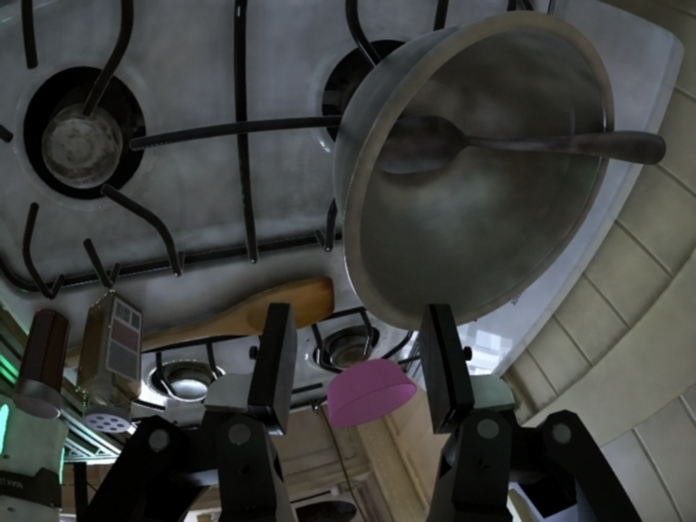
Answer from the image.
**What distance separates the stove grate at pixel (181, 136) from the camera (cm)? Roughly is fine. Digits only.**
15

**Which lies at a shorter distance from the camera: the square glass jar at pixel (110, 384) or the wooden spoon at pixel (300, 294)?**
square glass jar

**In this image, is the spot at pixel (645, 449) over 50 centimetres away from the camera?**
No

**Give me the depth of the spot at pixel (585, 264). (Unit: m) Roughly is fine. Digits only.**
0.28

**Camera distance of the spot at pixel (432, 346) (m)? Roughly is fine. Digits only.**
0.09

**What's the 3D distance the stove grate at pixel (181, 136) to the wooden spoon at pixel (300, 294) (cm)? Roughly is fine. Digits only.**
17

